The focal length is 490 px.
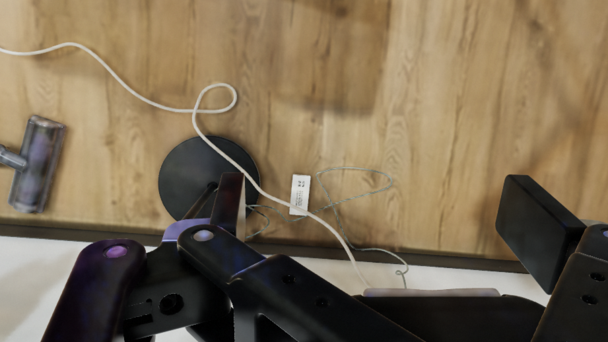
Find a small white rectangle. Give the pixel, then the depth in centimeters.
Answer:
(300,191), 135.0 centimeters

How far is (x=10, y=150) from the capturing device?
4.147ft

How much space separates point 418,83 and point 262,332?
50.57 inches

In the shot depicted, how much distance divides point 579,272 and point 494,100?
1.335 meters

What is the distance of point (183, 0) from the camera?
1.238 meters

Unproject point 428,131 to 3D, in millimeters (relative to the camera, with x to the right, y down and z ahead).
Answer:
(341, -108, 1344)

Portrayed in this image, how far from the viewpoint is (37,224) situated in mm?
1349

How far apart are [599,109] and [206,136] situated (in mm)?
1077

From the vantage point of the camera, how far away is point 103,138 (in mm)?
1306

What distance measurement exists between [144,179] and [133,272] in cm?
129.7

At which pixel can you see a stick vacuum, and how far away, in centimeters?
[43, 158], 126.0 centimeters

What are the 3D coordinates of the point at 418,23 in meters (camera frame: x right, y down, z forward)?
(0.300, -0.386, 1.279)

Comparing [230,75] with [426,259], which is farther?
[426,259]

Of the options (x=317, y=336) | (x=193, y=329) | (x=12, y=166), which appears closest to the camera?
(x=317, y=336)

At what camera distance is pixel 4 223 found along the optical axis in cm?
134.4

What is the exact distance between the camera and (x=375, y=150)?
134.8 centimetres

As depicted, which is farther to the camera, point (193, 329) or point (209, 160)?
point (209, 160)

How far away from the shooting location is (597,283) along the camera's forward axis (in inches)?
3.74

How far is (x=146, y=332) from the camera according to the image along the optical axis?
0.112 metres
